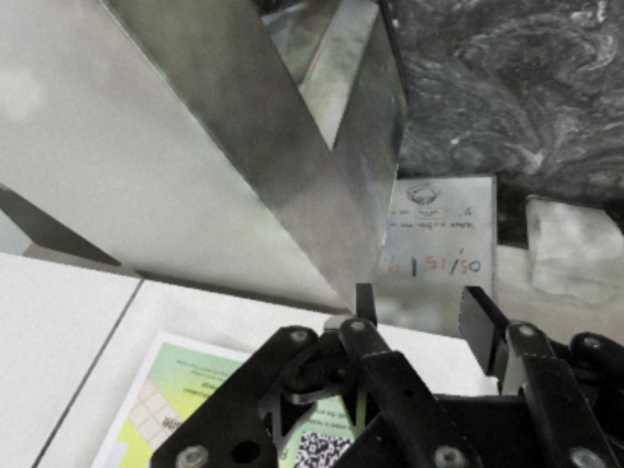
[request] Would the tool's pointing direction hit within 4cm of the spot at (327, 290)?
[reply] no
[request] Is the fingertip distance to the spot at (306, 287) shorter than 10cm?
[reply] no
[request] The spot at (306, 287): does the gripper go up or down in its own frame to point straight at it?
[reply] down
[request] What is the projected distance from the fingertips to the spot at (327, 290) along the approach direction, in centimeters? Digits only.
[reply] 15.9
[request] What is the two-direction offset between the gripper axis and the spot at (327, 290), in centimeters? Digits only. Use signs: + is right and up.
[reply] [-4.8, -6.4]
